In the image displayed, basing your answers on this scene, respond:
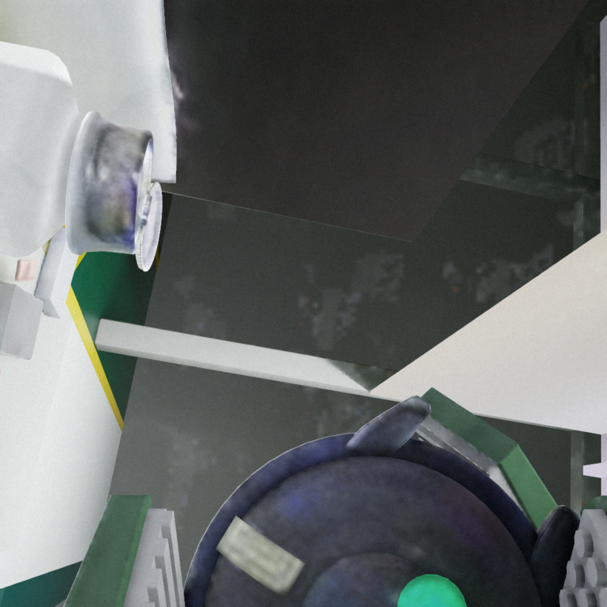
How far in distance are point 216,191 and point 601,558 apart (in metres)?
0.450

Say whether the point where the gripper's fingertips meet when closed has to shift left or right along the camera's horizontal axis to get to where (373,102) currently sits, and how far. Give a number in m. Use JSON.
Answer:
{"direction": "right", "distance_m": 0.031}

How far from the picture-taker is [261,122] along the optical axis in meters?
0.428

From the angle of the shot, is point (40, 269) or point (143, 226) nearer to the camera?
point (143, 226)

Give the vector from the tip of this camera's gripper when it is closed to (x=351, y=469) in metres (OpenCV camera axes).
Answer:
(-0.002, -0.011, 0.006)

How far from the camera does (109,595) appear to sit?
0.073 m

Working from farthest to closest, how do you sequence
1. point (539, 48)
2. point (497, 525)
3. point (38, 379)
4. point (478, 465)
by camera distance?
point (38, 379), point (539, 48), point (478, 465), point (497, 525)

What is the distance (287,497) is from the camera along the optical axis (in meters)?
0.096

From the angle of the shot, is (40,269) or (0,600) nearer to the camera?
(40,269)

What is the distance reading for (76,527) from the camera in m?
1.224

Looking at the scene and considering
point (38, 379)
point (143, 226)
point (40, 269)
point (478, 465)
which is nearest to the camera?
point (478, 465)

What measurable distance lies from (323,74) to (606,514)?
0.335 meters

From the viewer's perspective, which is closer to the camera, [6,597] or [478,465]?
[478,465]

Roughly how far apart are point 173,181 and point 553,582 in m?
0.429

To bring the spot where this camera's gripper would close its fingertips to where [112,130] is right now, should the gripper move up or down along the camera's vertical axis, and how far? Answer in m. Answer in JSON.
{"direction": "up", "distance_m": 0.089}

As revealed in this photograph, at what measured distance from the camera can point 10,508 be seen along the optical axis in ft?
2.252

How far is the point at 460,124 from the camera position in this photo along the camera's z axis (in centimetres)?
40.8

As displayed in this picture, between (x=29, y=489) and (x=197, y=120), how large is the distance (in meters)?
0.505

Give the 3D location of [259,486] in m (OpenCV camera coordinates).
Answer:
(-0.006, 0.025, 0.098)

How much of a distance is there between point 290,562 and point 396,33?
31.1cm

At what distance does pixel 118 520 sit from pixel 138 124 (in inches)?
15.18

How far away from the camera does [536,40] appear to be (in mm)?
345

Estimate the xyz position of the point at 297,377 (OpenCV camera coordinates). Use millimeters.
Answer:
(-8, 110, 1062)

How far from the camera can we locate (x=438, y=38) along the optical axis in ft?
1.151

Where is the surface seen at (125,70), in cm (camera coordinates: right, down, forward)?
(-9.7, -12.7, 39.2)

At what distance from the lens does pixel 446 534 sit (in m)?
0.093

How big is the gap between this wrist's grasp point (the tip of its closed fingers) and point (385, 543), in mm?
4
